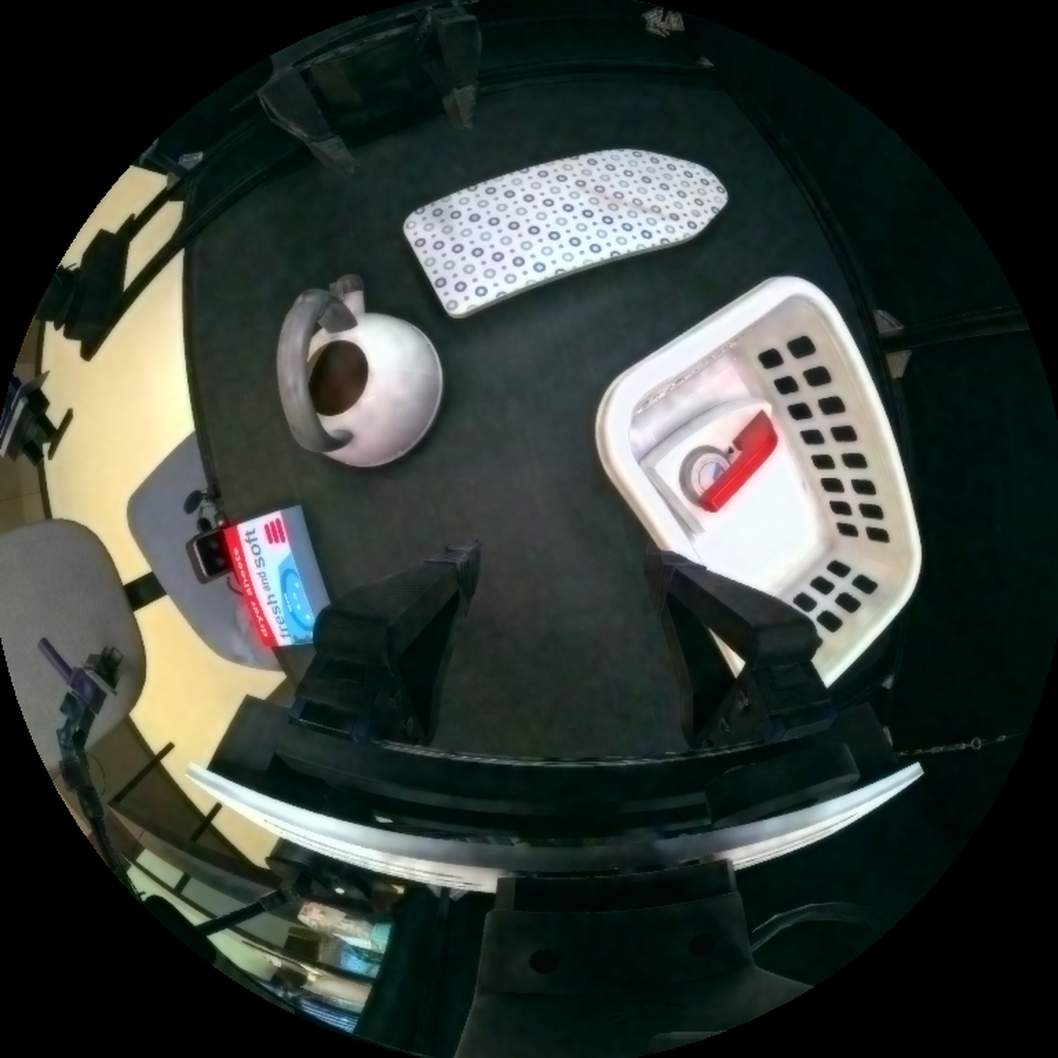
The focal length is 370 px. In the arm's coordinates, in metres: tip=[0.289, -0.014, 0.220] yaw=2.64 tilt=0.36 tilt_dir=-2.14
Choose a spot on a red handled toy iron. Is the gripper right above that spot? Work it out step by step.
Red handled toy iron: pixel (685, 464)
Where the gripper would land: (547, 502)
Gap right in the image ≈ 0.100 m
Gap up in the image ≈ 0.038 m
Image right, in the arm's axes = (cos(yaw), sin(yaw)) = (cos(2.64), sin(2.64)) = (-0.877, 0.481)
Image up, in the arm's axes = (-sin(yaw), cos(yaw)) = (-0.481, -0.877)
Move = gap right × image right + gap up × image up = 0.100 × (-0.877, 0.481) + 0.038 × (-0.481, -0.877) = (-0.106, 0.015) m
Goal = tip + move = (0.289, -0.014) + (-0.106, 0.015) = (0.183, 0.001) m
Length of the move = √((-0.106)² + 0.015²) = 0.107 m
Lined up (within 0.02 m)? 0.107 ≥ 0.02, so no
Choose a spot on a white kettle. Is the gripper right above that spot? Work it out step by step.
White kettle: pixel (339, 411)
Where the gripper would land: (547, 502)
Gap right in the image ≈ -0.178 m
Gap up in the image ≈ 0.075 m
Image right, in the arm's axes = (cos(yaw), sin(yaw)) = (cos(2.64), sin(2.64)) = (-0.877, 0.481)
Image up, in the arm's axes = (-sin(yaw), cos(yaw)) = (-0.481, -0.877)
Move = gap right × image right + gap up × image up = -0.178 × (-0.877, 0.481) + 0.075 × (-0.481, -0.877) = (0.120, -0.151) m
Goal = tip + move = (0.289, -0.014) + (0.120, -0.151) = (0.409, -0.165) m
Length of the move = √(0.120² + (-0.151)²) = 0.193 m
Lined up (within 0.02 m)? 0.193 ≥ 0.02, so no
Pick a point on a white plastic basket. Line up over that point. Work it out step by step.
White plastic basket: pixel (779, 514)
Where the gripper would land: (547, 502)
Gap right in the image ≈ 0.214 m
Gap up in the image ≈ 0.002 m
Image right, in the arm's axes = (cos(yaw), sin(yaw)) = (cos(2.64), sin(2.64)) = (-0.877, 0.481)
Image up, in the arm's axes = (-sin(yaw), cos(yaw)) = (-0.481, -0.877)
Move = gap right × image right + gap up × image up = 0.214 × (-0.877, 0.481) + 0.002 × (-0.481, -0.877) = (-0.189, 0.101) m
Goal = tip + move = (0.289, -0.014) + (-0.189, 0.101) = (0.100, 0.087) m
Length of the move = √((-0.189)² + 0.101²) = 0.214 m
Lined up to begin with (within 0.02 m)? 0.214 ≥ 0.02, so no
